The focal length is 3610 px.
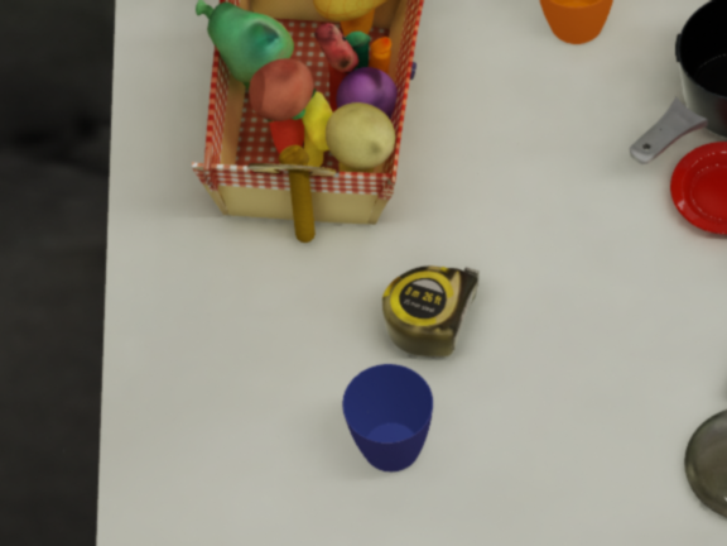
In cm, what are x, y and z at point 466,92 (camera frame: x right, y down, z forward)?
(9.5, -16.6, 333.6)

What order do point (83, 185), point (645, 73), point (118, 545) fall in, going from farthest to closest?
point (83, 185) → point (645, 73) → point (118, 545)

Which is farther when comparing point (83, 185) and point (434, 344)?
point (83, 185)

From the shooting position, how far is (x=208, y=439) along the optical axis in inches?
124.46

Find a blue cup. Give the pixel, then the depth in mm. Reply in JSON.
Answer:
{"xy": [393, 444], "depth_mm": 3061}

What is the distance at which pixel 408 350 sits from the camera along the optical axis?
3.182m

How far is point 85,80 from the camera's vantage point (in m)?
4.292

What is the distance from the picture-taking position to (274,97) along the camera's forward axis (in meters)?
3.175

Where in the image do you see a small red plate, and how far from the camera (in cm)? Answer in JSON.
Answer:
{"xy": [726, 186], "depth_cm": 326.6}

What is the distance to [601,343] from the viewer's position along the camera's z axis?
3.192 meters

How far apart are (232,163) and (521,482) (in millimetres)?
413

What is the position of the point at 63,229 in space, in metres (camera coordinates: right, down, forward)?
(-0.347, -0.050, 4.185)

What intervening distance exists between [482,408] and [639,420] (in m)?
0.137

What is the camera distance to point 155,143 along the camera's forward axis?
3.324 metres

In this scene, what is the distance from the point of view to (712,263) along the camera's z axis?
3.229 metres

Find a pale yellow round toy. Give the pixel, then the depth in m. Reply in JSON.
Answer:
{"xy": [365, 134], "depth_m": 3.161}

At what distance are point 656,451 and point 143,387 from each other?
0.456m

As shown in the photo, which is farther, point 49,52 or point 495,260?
point 49,52

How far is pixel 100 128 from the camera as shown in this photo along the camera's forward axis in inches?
167.54

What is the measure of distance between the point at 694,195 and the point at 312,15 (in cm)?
39.9
